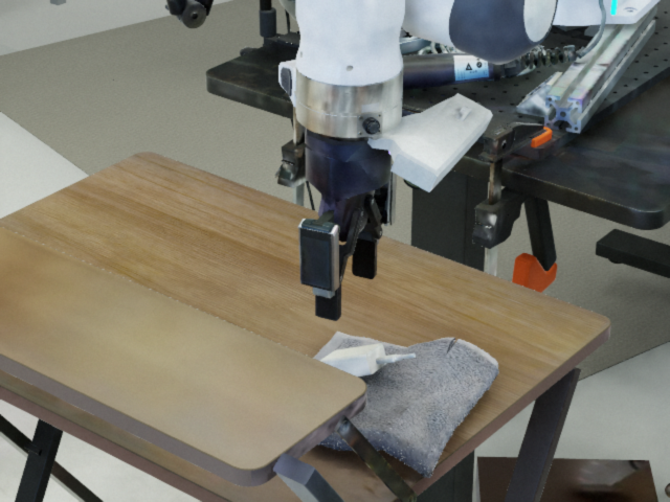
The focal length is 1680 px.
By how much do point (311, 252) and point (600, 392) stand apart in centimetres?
151.1

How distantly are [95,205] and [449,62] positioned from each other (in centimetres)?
42.2

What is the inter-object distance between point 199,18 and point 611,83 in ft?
1.640

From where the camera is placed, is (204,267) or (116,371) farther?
(204,267)

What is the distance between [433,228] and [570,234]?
1.389m

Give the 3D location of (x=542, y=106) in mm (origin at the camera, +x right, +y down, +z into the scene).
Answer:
(227, -159, 1836)

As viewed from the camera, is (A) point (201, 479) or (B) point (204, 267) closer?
(A) point (201, 479)

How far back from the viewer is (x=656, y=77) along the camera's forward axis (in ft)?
6.436

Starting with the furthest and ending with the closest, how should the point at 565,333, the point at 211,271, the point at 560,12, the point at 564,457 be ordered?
the point at 564,457 → the point at 560,12 → the point at 211,271 → the point at 565,333

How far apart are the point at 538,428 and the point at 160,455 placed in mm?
386

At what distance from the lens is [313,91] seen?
1.353 meters

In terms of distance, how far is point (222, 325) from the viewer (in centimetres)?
136.7

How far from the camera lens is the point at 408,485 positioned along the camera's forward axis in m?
1.374

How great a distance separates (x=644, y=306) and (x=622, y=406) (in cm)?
33.3

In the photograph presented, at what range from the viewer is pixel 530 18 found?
133.5 cm

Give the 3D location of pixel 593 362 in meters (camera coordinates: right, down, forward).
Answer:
(0.444, 0.192, 2.886)

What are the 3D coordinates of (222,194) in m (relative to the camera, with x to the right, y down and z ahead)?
(-0.125, -0.063, 1.866)

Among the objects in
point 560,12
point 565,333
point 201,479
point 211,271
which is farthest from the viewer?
point 560,12

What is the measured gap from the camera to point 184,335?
135.5 centimetres

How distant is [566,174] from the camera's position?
174.7 cm

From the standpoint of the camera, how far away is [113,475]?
259.4 cm

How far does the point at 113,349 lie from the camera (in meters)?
1.336

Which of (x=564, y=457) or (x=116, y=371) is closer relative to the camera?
(x=116, y=371)
